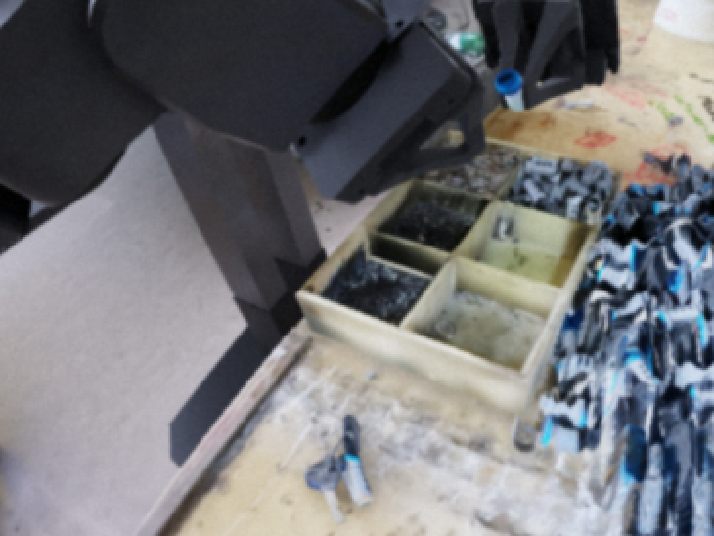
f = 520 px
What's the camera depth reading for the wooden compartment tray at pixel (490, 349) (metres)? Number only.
0.362
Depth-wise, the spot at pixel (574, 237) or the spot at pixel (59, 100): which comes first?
spot at pixel (59, 100)
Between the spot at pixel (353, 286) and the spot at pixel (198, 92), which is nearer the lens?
spot at pixel (198, 92)
